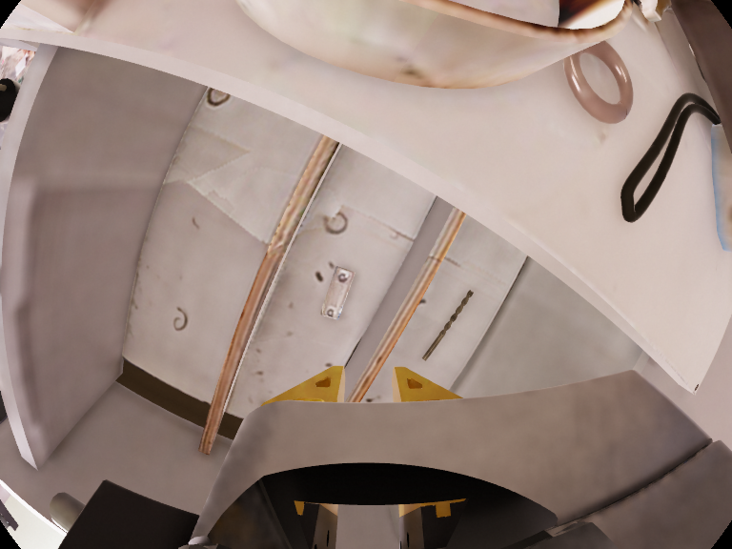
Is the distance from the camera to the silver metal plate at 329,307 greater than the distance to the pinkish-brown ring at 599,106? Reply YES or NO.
YES.
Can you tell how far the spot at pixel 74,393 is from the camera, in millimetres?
Somewhere near 160 mm.
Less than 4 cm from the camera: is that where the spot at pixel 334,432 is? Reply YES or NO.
YES.
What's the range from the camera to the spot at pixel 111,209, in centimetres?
Roughly 15.8 cm from the viewpoint.
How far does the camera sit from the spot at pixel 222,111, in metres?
The camera is 0.209 m from the spot at pixel 222,111.
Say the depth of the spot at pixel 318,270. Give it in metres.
It's 0.254 m away.
